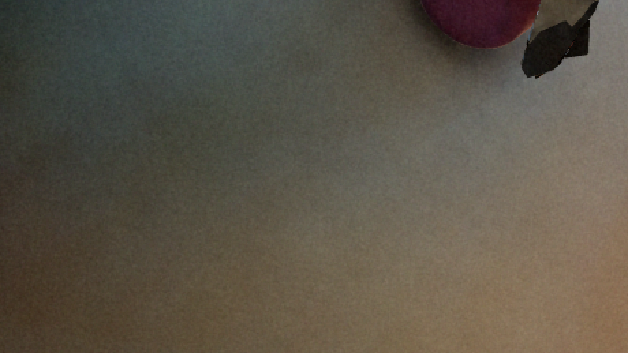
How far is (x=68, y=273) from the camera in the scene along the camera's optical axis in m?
0.499

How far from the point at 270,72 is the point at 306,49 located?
0.089 ft

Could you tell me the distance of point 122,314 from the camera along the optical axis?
503 millimetres

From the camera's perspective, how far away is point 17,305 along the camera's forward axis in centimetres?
48.1

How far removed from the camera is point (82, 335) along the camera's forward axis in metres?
0.490

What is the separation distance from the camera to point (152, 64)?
570 millimetres

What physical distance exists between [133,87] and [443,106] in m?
0.160

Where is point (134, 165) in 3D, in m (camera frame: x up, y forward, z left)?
(0.004, 0.540, 0.063)

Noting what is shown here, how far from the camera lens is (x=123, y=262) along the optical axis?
51.5cm

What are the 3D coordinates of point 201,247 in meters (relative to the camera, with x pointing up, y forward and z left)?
(-0.025, 0.538, 0.040)

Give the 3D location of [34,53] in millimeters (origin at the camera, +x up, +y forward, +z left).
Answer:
(43, 539, 98)

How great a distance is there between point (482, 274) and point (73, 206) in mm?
186

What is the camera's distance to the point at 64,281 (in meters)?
0.496

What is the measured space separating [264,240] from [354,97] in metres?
0.098

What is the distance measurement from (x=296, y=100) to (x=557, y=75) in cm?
17.4

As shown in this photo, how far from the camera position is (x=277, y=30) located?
623mm

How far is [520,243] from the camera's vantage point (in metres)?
0.645

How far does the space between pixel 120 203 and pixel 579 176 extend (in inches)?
9.99
